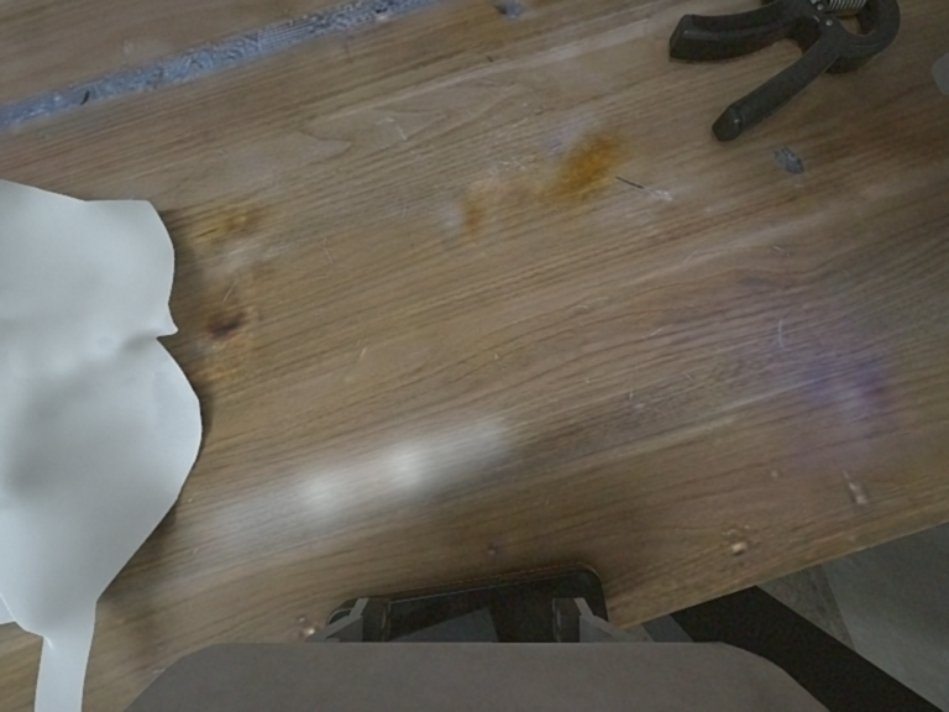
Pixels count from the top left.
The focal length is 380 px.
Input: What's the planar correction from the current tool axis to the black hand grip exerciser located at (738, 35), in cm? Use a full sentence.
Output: 17.9 cm to the right and 34.5 cm up should do it.
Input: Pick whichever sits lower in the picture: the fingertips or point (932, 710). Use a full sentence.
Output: In the picture, point (932, 710) appears lower than the fingertips.
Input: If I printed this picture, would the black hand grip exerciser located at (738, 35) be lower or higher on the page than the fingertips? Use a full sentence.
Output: In the picture, the black hand grip exerciser located at (738, 35) appears higher than the fingertips.
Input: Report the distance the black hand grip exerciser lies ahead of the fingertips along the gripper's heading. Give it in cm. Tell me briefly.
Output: Still 4.0 cm.
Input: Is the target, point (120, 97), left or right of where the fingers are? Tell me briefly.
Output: Going by the photo, left.
